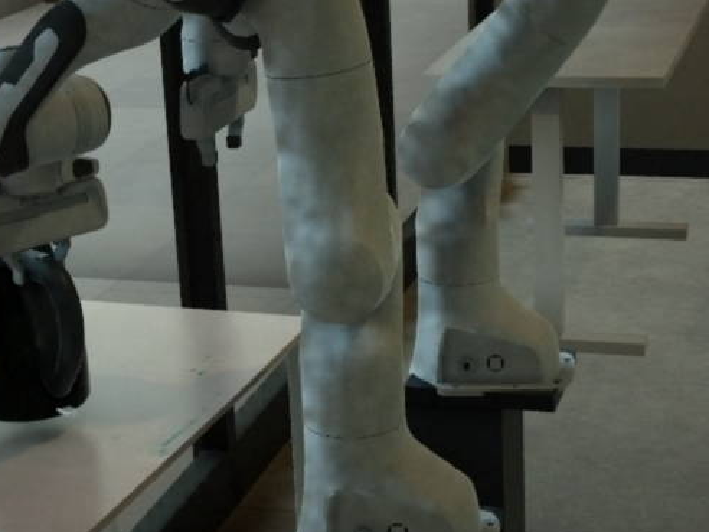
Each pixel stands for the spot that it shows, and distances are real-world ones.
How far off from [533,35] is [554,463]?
1868mm

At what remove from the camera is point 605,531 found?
3.52 metres

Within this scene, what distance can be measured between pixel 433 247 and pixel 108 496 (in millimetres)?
537

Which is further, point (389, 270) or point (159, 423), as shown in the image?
point (159, 423)

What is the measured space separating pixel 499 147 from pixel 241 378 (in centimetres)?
48.6

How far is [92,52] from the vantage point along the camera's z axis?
1875 mm

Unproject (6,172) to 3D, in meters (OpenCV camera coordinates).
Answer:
(-0.399, -0.107, 1.976)

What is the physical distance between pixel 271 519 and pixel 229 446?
0.583ft

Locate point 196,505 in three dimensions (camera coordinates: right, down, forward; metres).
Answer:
(-0.318, 0.482, 3.479)

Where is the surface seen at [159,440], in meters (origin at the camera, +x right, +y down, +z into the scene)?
(-0.251, 0.224, 2.220)

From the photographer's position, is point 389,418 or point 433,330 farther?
point 433,330

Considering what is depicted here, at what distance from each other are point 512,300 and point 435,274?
0.12m

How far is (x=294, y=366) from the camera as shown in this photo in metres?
2.64

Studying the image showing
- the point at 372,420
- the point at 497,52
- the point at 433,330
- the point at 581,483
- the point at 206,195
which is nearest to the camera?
the point at 372,420

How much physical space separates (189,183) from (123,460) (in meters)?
1.37

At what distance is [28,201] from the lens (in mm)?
2115

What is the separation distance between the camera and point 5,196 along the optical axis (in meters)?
2.10

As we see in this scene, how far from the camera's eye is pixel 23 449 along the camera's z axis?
2213 millimetres

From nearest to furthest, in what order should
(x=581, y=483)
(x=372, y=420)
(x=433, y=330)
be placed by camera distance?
(x=372, y=420)
(x=433, y=330)
(x=581, y=483)

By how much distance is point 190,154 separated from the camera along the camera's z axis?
3.45m

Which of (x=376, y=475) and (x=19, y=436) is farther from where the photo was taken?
(x=19, y=436)

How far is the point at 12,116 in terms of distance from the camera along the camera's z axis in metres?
1.93

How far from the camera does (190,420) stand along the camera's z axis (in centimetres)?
227.9
